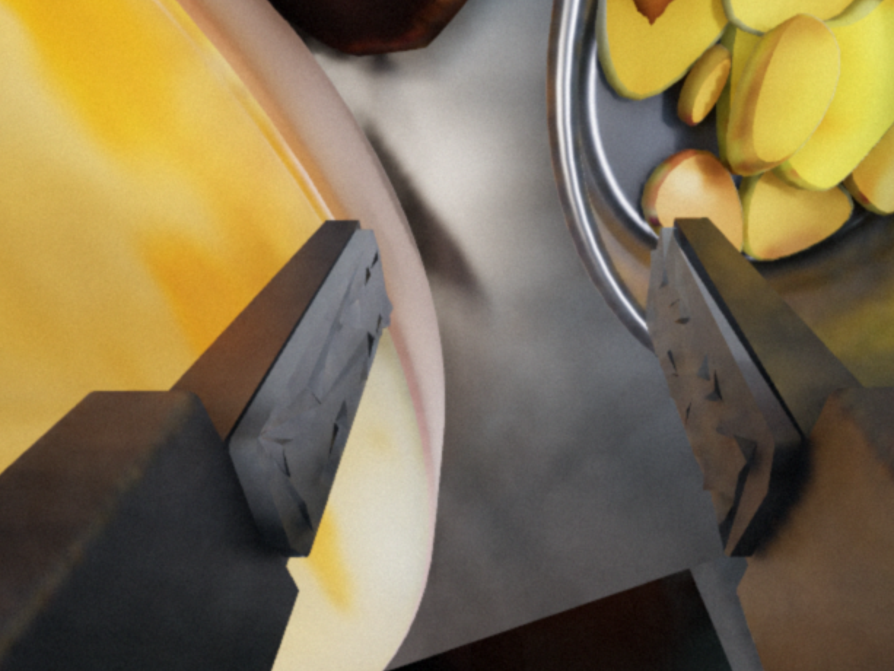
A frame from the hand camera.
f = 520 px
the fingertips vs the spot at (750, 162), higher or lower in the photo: lower
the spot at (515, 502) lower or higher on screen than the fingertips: lower
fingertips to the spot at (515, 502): 8 in
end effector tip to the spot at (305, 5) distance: 5 in
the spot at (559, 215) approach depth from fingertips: 5 in
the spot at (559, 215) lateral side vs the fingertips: right
